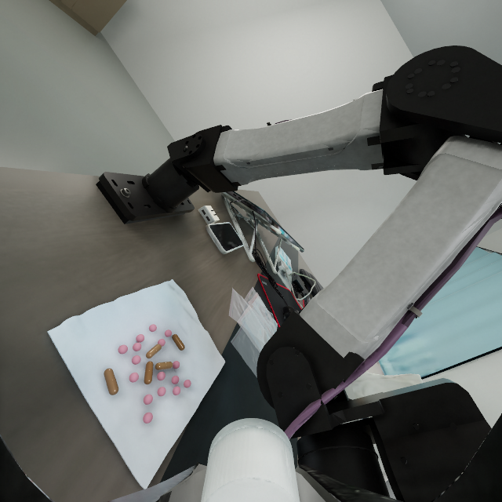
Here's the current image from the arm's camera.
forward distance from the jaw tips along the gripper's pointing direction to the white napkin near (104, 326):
13.5 cm
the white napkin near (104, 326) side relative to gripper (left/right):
Left
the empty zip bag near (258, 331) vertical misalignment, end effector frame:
Down by 12.5 cm
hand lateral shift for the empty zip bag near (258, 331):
Right by 1.5 cm
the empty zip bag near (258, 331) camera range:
48.3 cm
